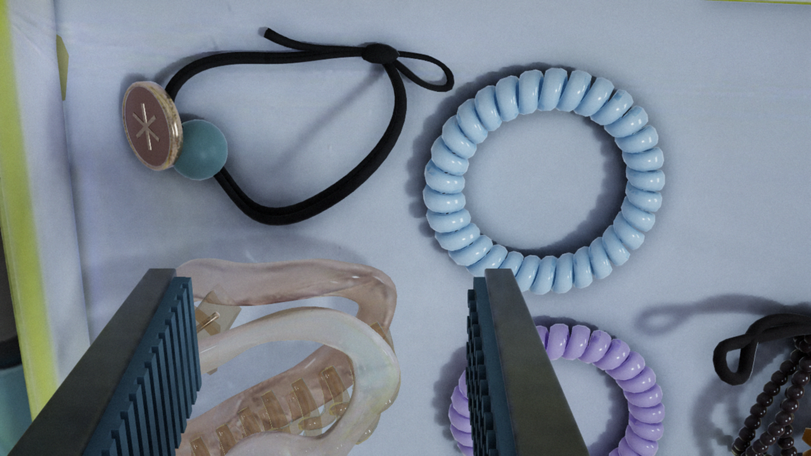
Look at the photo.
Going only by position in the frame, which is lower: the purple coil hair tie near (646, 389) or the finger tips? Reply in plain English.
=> In the frame, the purple coil hair tie near (646, 389) appears lower than the finger tips.
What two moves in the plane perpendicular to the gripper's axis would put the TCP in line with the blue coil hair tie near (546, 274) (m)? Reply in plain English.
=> Move the gripper 0.047 m to the right and 0.016 m down.
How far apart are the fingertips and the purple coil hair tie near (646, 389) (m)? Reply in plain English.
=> I estimate 0.104 m.
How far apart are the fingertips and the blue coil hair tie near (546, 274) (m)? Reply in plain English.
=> I estimate 0.074 m.
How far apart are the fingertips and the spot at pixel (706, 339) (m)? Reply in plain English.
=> I estimate 0.117 m.
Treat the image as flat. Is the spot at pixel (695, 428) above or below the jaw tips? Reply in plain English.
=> In the image, the spot at pixel (695, 428) is below the jaw tips.
